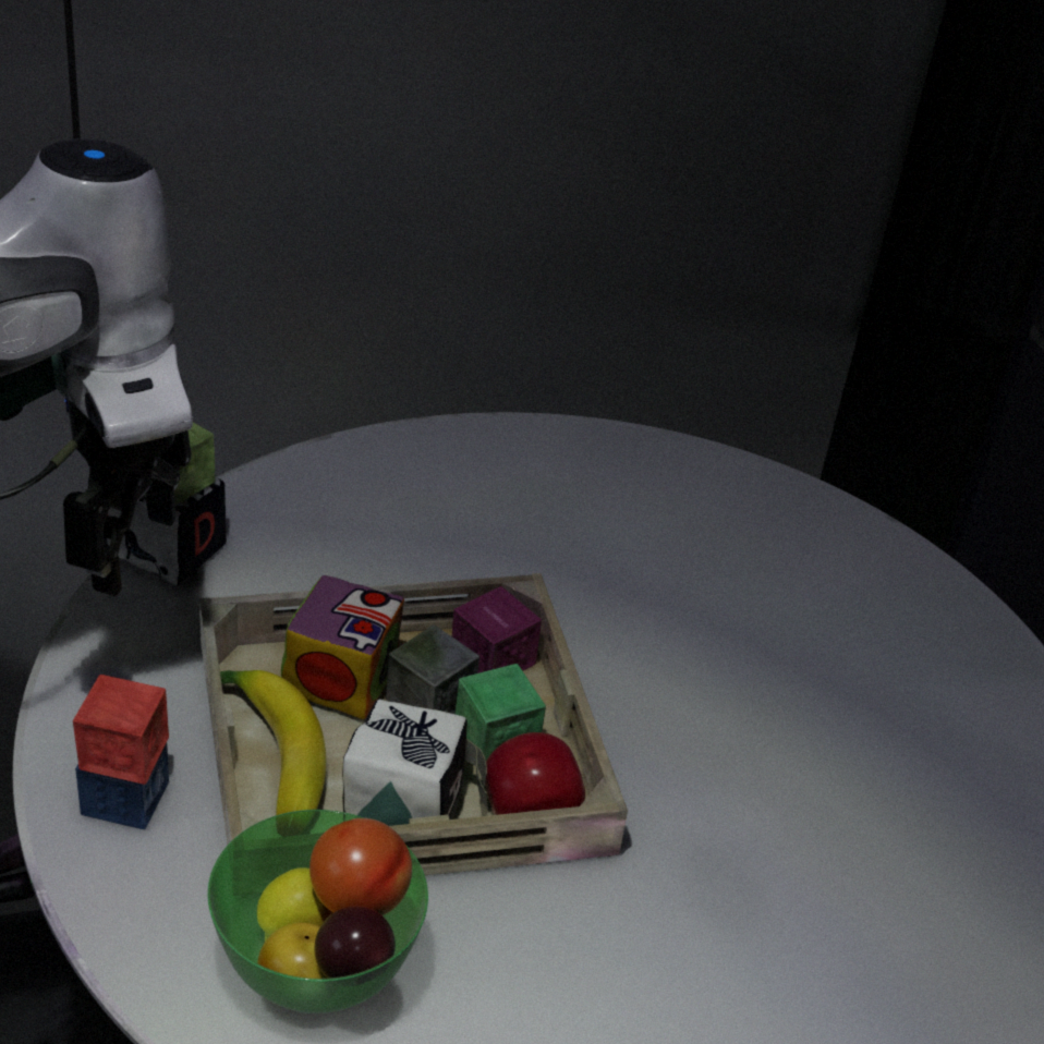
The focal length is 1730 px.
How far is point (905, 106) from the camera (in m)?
2.045
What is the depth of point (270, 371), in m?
2.077
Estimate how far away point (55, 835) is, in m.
1.329
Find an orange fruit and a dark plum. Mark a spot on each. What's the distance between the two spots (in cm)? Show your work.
Orange fruit: pixel (381, 863), depth ≈ 118.5 cm
Dark plum: pixel (342, 934), depth ≈ 114.7 cm
Difference in the image plane ≈ 4.8 cm
Depth difference = 118.5 - 114.7 = 3.8 cm
Total distance = √(difference in the image plane² + depth difference²) = √(4.8² + 3.8²) = 6.1 cm
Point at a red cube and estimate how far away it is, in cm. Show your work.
Location: (118, 708)
Opposite edges: (110, 776), (131, 681)
Apparent size = √((131 - 110)² + (776 - 681)²) = 97 px
True size ≈ 7.4 cm
Distance from the camera = focal length · true size / apparent size = 1730 · 7.4 / 97 = 132.0 cm
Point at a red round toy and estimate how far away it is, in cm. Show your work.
Location: (530, 775)
Opposite edges: (486, 776), (578, 767)
Apparent size = √((578 - 486)² + (776 - 767)²) = 92 px
True size ≈ 7.1 cm
Distance from the camera = focal length · true size / apparent size = 1730 · 7.1 / 92 = 133.5 cm
